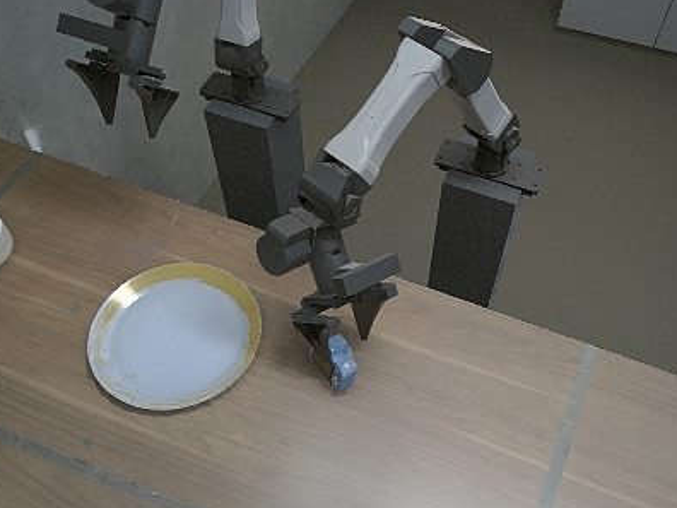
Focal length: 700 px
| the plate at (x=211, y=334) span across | 25.9 cm |
